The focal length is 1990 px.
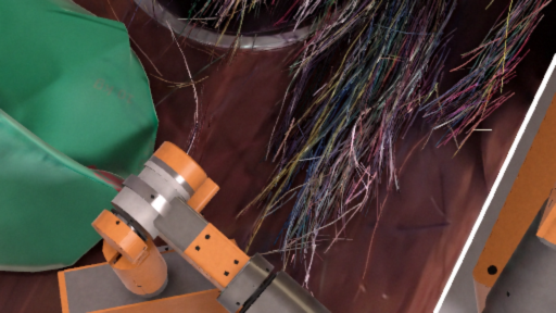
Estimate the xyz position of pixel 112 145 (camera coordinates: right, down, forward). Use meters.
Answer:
(-0.163, -0.011, 1.955)

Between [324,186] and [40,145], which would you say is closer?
[40,145]

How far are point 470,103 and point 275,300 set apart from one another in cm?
44.8

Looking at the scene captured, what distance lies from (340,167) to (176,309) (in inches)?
10.53

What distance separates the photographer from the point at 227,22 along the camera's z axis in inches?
79.43

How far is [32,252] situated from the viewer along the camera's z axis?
1.90 metres

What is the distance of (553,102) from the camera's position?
2.45 metres

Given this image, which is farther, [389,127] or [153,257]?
[389,127]

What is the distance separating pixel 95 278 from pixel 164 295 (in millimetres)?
64

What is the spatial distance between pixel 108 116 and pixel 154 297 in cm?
30.2

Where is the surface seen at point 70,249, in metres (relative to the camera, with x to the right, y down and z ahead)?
(-0.199, 0.089, 1.904)

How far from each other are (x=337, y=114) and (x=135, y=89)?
204 millimetres

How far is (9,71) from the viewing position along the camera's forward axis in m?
1.97

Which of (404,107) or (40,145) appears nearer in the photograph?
(40,145)

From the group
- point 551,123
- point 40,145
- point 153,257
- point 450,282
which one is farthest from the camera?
point 551,123

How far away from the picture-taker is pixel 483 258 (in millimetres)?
2400

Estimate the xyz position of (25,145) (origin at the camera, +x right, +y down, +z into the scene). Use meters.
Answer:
(-0.222, -0.010, 1.754)

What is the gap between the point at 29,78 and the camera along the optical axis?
1.96m

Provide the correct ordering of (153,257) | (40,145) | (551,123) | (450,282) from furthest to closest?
(551,123) → (450,282) → (40,145) → (153,257)

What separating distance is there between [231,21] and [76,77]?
0.570 ft

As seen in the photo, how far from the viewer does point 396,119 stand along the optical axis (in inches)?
76.60

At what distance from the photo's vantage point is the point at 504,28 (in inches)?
77.23

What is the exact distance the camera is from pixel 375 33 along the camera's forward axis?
1.98 m
